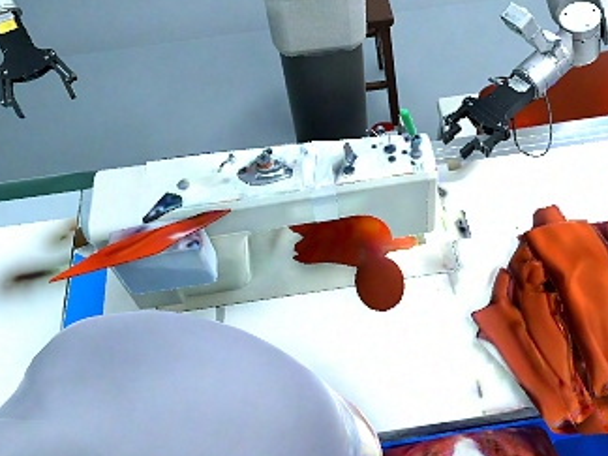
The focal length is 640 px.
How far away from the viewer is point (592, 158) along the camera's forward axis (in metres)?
1.15

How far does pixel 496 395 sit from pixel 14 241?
874mm

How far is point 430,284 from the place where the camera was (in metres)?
1.04

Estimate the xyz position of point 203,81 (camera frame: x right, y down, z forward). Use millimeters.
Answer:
(-384, -565, 2508)

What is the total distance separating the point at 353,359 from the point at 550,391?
11.43 inches

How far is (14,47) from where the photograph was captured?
989 mm

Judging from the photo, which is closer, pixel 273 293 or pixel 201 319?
pixel 201 319

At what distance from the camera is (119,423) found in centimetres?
66.7

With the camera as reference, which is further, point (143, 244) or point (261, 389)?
point (143, 244)

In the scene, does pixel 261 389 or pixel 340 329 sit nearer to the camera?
pixel 261 389

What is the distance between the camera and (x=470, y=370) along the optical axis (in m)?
0.95

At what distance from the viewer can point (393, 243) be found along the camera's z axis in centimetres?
109.4

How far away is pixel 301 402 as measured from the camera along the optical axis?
73.1 centimetres

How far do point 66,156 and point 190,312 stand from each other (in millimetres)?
1496

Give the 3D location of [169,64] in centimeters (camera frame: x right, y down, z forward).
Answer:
(-52.8, -64.8, 258.8)

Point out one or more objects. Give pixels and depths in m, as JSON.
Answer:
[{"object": "white sewing machine", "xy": [220, 265], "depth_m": 1.024}]

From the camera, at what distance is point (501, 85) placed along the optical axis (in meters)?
0.94

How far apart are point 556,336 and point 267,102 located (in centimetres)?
169.6
